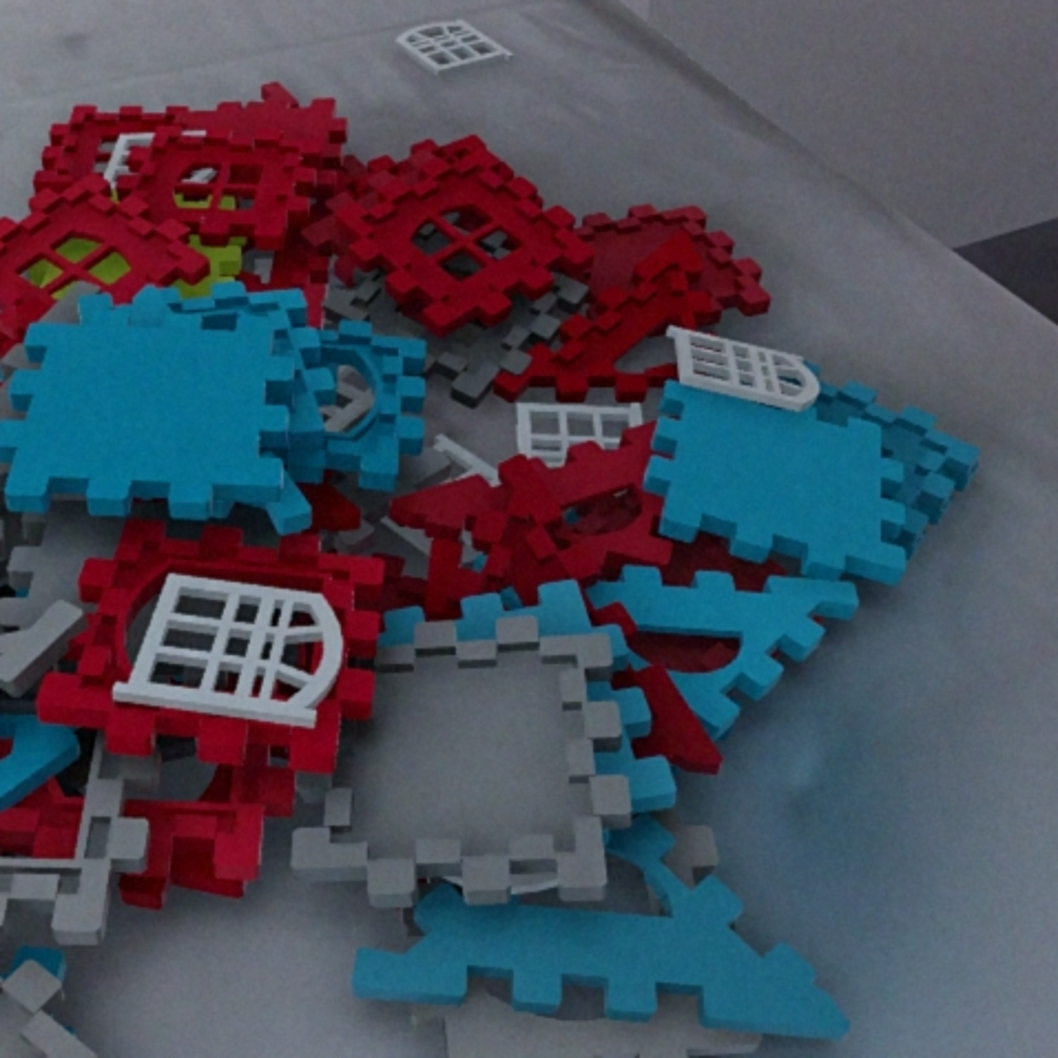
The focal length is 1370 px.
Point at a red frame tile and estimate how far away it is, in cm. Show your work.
Position in the image: (339, 578)
Edges: (81, 631), (351, 657)
Span in pixels = √((351 − 81)² + (657 − 631)²) = 271 px
True span ≈ 4.5 cm
Depth = focal length × true span ÷ span in pixels = 1370 × 4.5 ÷ 271 = 22.7 cm
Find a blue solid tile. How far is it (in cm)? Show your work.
Position in the image: (171, 381)
Edges: (11, 408), (287, 420)
Span in pixels = √((287 − 11)² + (420 − 408)²) = 276 px
True span ≈ 5.3 cm
Depth = focal length × true span ÷ span in pixels = 1370 × 5.3 ÷ 276 = 26.3 cm
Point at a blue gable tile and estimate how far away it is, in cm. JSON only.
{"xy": [764, 623], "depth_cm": 26.0}
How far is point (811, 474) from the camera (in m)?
0.288
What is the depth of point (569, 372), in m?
0.330
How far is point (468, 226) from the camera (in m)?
0.364
